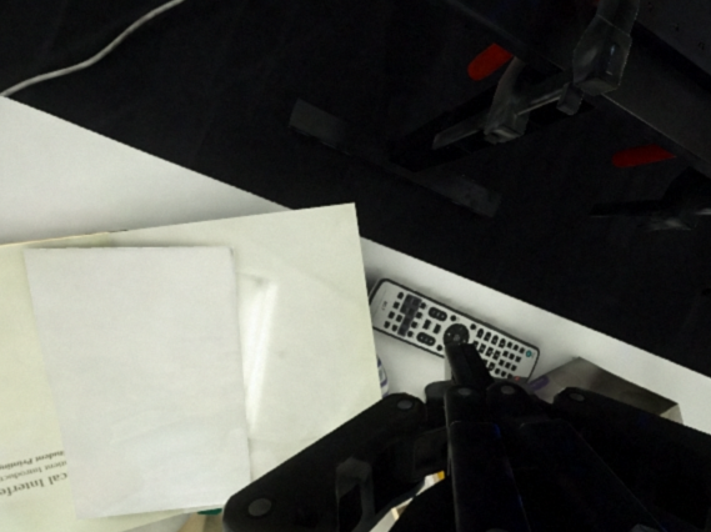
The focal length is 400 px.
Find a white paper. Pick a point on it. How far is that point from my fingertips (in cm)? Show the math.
Where the fingertips would meet: pixel (458, 365), depth ≈ 16.8 cm
White paper: pixel (116, 365), depth ≈ 30.6 cm
Forward = object depth - fingertip depth = 30.6 - 16.8 = 13.8 cm
Right of the fingertips ≈ -23.7 cm
Down from the fingertips ≈ 2.8 cm
Straight-line distance = sqrt(forward^2 + right^2 + down^2) = sqrt(13.8^2 + (-23.7)^2 + 2.8^2) = 27.6 cm
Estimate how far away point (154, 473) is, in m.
0.325
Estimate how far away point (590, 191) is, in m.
1.348
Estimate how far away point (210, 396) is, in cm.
32.1
